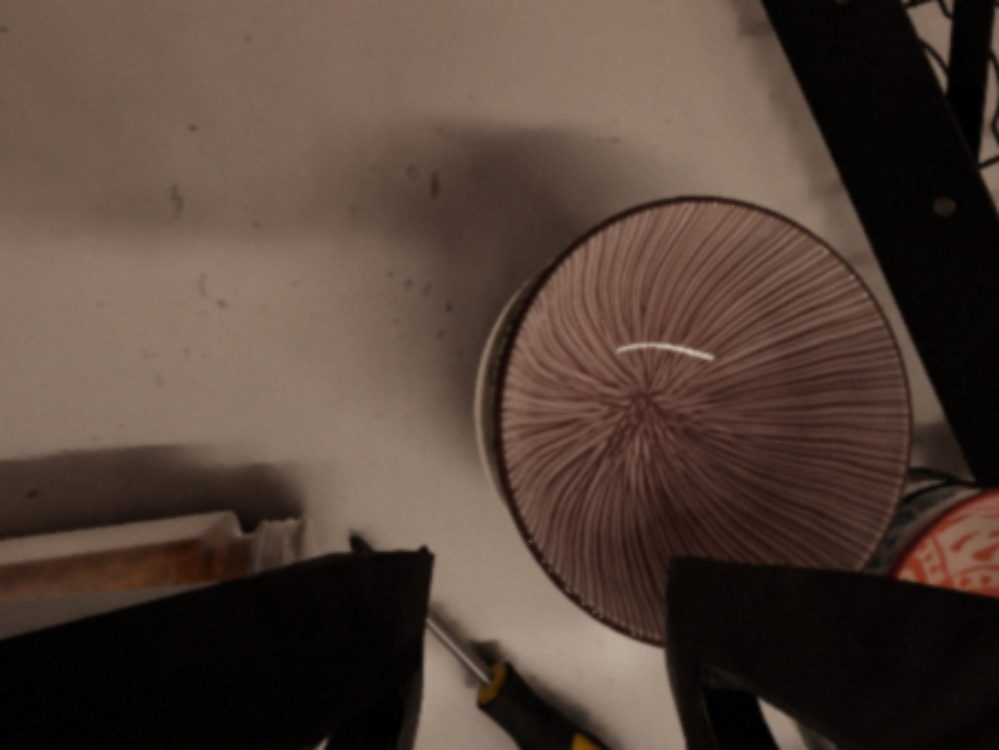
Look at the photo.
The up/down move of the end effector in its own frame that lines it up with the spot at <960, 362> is 0.024 m up.
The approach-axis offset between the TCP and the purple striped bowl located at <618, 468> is 0.104 m.
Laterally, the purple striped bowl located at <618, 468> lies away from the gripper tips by 0.033 m to the right.
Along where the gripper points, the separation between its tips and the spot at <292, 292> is 0.135 m.
